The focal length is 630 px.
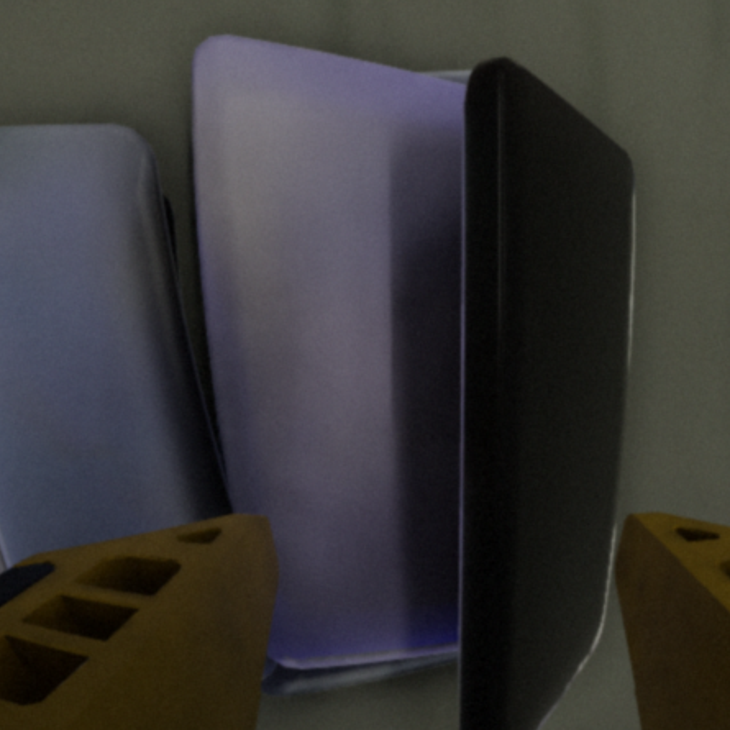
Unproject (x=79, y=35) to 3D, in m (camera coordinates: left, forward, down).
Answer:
(0.083, 0.146, -0.089)

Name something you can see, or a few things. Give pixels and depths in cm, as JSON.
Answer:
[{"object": "black phone", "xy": [552, 386], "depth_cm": 12.7}, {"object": "pale phone", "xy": [61, 348], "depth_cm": 14.2}]

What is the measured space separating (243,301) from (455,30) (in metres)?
0.099

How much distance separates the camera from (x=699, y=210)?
0.596ft

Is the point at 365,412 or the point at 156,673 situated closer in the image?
the point at 156,673

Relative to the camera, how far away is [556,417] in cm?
13.1

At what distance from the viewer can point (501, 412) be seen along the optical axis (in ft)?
0.358

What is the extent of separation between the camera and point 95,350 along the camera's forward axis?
0.471 feet

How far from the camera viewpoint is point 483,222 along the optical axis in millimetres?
104

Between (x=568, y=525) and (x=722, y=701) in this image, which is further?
(x=568, y=525)

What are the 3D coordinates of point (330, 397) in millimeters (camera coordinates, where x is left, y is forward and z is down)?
(8, 148, 8)

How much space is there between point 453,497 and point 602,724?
5.62 inches

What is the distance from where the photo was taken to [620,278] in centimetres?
16.3

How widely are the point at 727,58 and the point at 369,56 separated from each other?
128mm

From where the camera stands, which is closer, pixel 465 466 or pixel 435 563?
pixel 465 466

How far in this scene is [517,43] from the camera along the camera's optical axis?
0.537 ft

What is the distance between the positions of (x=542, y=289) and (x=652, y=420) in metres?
0.101

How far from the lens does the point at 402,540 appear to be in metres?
0.158
